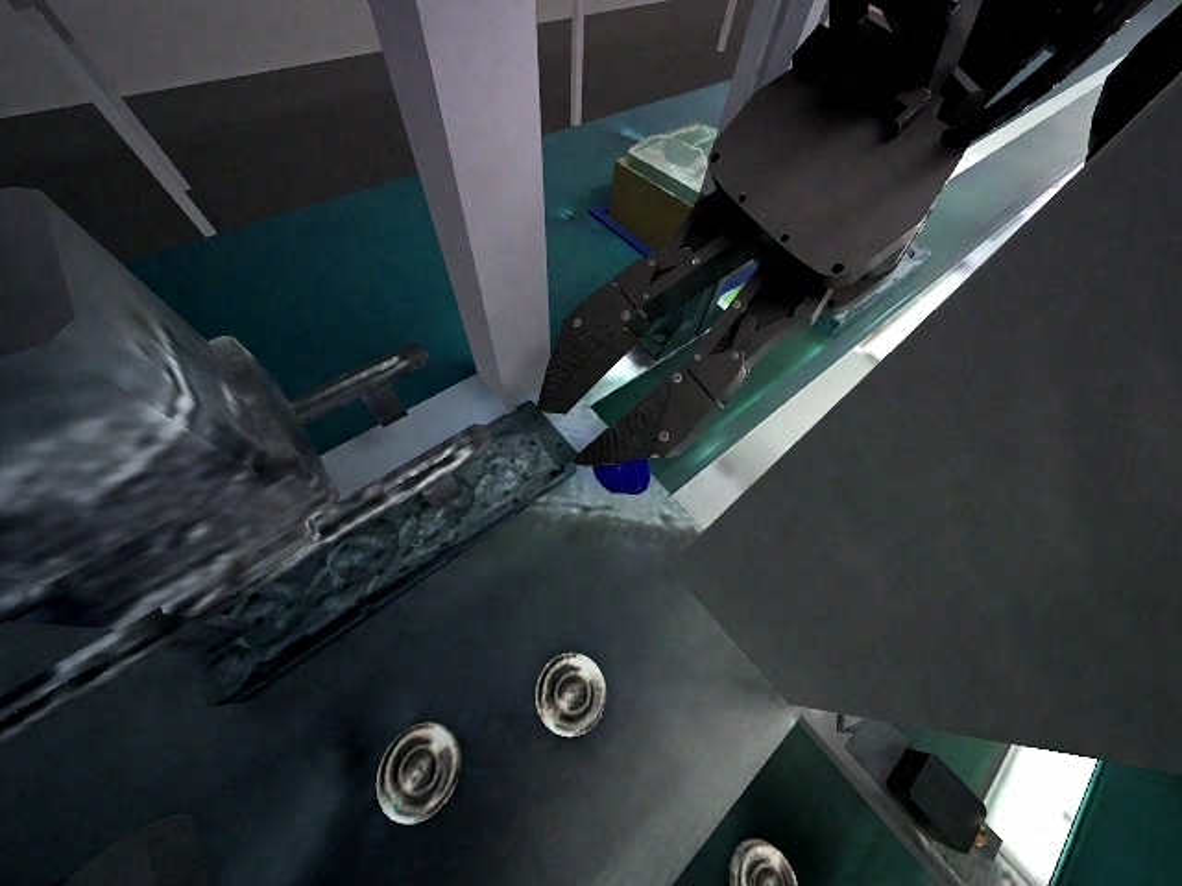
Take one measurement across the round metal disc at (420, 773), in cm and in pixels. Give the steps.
Real span: about 3.5 cm
Edges: (384, 755), (452, 789)
Apparent span = sqrt((452 - 384)^2 + (789 - 755)^2) = 76 px
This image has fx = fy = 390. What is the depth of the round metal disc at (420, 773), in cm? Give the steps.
Depth = focal length * real span / apparent span = 390 * 3.5 / 76 = 18.0 cm
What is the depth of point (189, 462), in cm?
11.2
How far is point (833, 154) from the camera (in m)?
0.139
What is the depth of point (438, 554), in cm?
21.5
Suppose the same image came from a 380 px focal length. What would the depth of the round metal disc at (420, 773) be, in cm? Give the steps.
Depth = focal length * real span / apparent span = 380 * 3.5 / 76 = 17.5 cm
